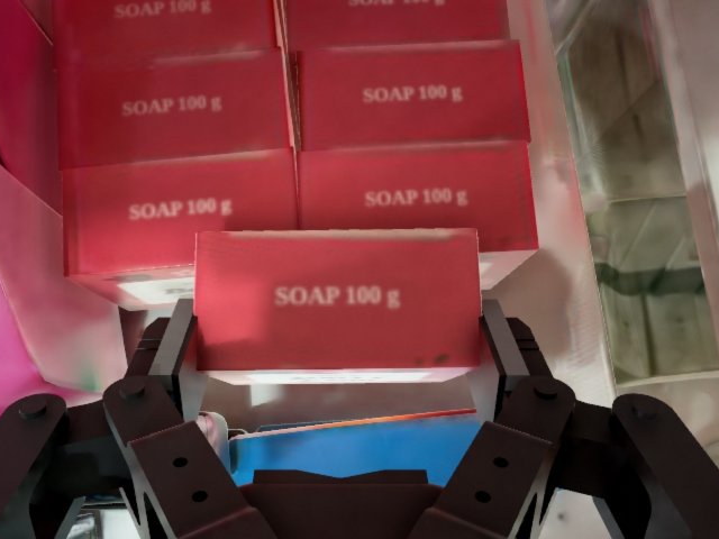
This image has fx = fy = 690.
[request] Depth of the red carton seen at column 325, row 303 from the viewer? I need it in cm. Reply in plain English.
[reply] In camera coordinates, the red carton seen at column 325, row 303 has a depth of 17.2 centimeters.
[request] Judging by depth only, is the spot at column 114, row 206 nearer to the viewer than the spot at column 245, row 330?
[reply] nope
[request] When you look at this picture and think about how far things are from the camera, which would you say is nearer, the spot at column 419, row 435 or the spot at column 199, row 297? Reply in plain English.
[reply] Between the spot at column 419, row 435 and the spot at column 199, row 297, the one that comes first in depth is the spot at column 199, row 297.
[request] Distance, the spot at column 419, row 435 to the red carton seen at column 325, row 303? I need it in cm. Reply in plain English.
[reply] Straight-line distance, the spot at column 419, row 435 to the red carton seen at column 325, row 303: 6.4 centimeters.
[request] Are the camera and the spot at column 539, row 357 separated by more than 32 centimeters?
[reply] nope
[request] What depth would a depth sensor at the camera report for the spot at column 474, row 350? I need it in cm. Reply in plain English.
[reply] In this image, the depth of the spot at column 474, row 350 is roughly 17.1 centimeters.
